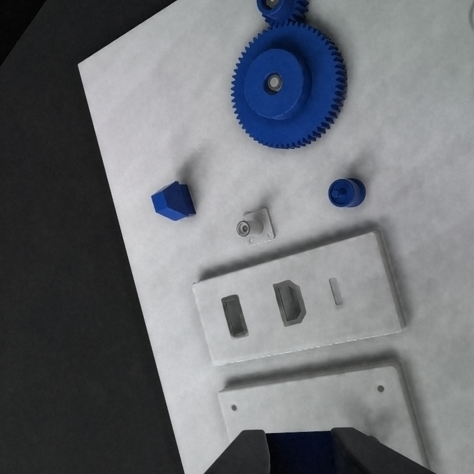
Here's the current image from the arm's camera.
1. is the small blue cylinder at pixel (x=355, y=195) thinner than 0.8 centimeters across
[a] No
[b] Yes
[a]
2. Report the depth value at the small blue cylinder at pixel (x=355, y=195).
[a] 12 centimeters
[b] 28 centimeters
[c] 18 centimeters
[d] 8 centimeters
[b]
